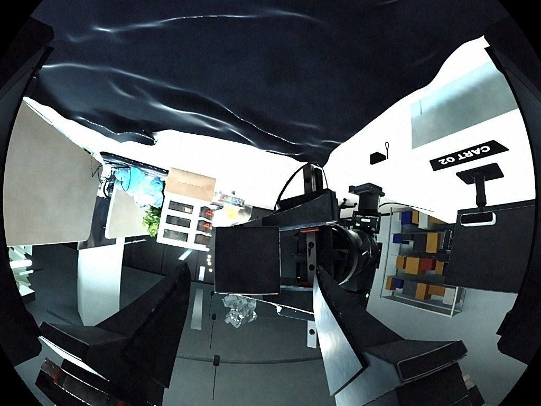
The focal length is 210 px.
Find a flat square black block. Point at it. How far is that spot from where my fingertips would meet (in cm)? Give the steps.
Where the fingertips would meet: at (251, 272), depth ≈ 10.7 cm
Flat square black block: at (252, 270), depth ≈ 11.4 cm
Forward = object depth − fingertip depth = 11.4 − 10.7 = 0.7 cm
Right of the fingertips ≈ 0.0 cm
Down from the fingertips ≈ 0.1 cm
Total distance = √(forward² + right² + down²) = √(0.7² + 0.0² + 0.1²) = 0.7 cm
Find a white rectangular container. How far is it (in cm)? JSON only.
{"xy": [189, 228], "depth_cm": 73.3}
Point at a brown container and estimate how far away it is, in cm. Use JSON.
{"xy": [179, 179], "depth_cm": 67.0}
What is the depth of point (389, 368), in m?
0.035
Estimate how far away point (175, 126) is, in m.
0.358
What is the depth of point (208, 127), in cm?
35.2
